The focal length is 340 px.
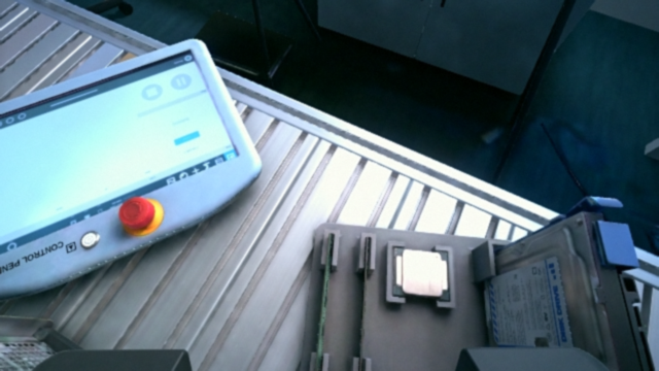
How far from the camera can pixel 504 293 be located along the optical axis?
29.5cm

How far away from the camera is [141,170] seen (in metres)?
0.35

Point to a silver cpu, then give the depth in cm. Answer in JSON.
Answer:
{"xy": [413, 278], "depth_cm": 32.9}

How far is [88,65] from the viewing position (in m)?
0.46

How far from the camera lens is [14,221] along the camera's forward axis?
0.33 metres

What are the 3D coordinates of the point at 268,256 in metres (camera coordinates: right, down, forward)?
(-0.066, 0.076, 0.369)

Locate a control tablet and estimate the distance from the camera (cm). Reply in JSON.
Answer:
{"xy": [108, 126], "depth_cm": 37.7}

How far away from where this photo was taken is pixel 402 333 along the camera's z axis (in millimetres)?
322

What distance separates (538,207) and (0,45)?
28.43 inches

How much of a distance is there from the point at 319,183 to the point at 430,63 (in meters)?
1.31

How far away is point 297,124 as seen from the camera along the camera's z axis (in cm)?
42.6

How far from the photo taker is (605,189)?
1326mm

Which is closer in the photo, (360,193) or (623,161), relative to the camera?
(360,193)

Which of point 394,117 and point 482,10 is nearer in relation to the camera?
point 482,10

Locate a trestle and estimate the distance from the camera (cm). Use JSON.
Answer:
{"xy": [521, 114], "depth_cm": 104.4}

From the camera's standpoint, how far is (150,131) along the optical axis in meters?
0.37

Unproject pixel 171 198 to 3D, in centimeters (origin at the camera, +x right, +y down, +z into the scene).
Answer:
(-15.6, 1.3, 33.9)

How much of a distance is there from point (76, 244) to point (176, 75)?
0.21 m

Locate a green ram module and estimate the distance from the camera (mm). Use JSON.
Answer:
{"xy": [328, 250], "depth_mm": 329}

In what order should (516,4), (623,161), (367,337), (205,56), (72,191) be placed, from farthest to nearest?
1. (623,161)
2. (516,4)
3. (205,56)
4. (72,191)
5. (367,337)

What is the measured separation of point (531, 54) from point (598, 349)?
136.9 centimetres
